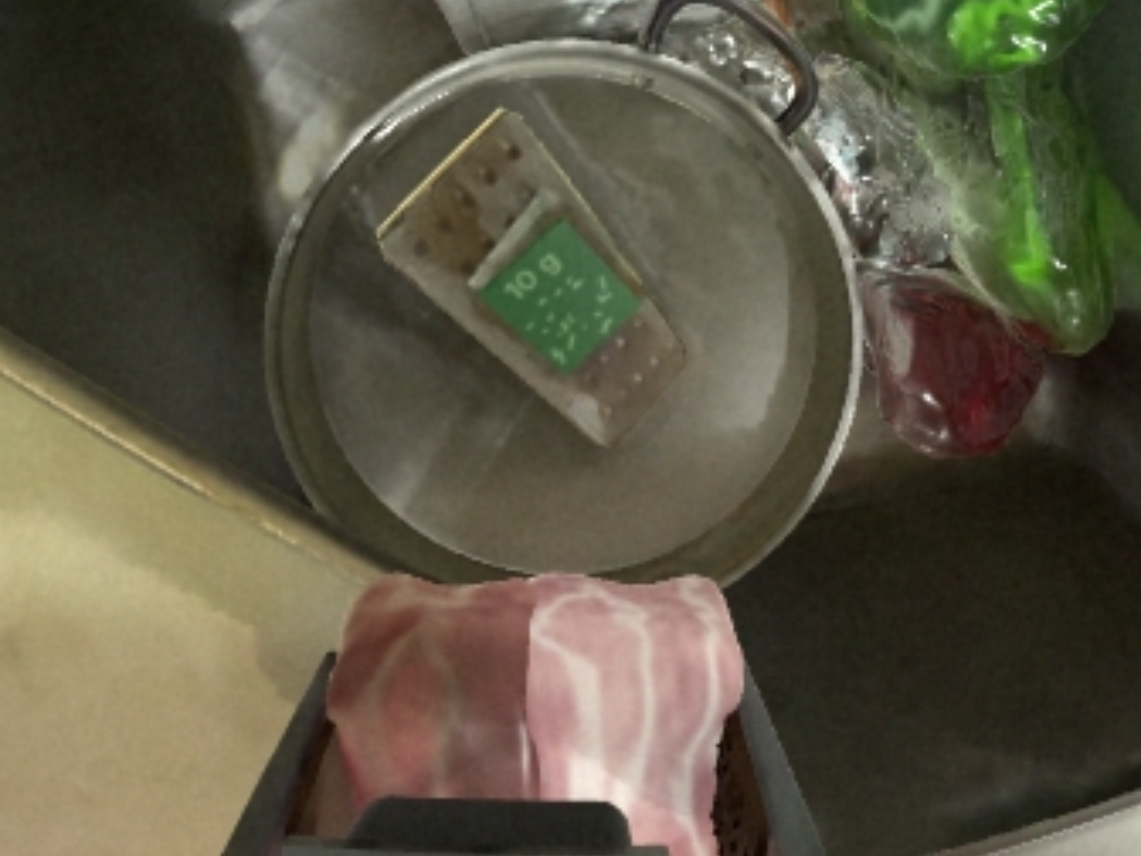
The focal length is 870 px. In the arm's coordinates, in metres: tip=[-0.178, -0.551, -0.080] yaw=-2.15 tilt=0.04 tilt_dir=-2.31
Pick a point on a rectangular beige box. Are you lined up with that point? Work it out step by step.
Rectangular beige box: at (606, 395)
Spot straight below the gripper: (533, 683)
Error right in the image ≈ 0.033 m
Error up in the image ≈ -0.001 m
Image right, in the arm's axes = (cos(yaw), sin(yaw)) = (cos(-2.15), sin(-2.15)) = (-0.547, -0.837)
Image up, in the arm's axes = (-sin(yaw), cos(yaw)) = (0.837, -0.547)
Move = error right × image right + error up × image up = 0.033 × (-0.547, -0.837) + (-0.001) × (0.837, -0.547) = (-0.019, -0.027) m
Target = tip + move = (-0.178, -0.551) + (-0.019, -0.027) = (-0.197, -0.578) m
Length of the move = √((-0.019)² + (-0.027)²) = 0.033 m
Lined up (within 0.02 m)? 0.033 ≥ 0.02, so no
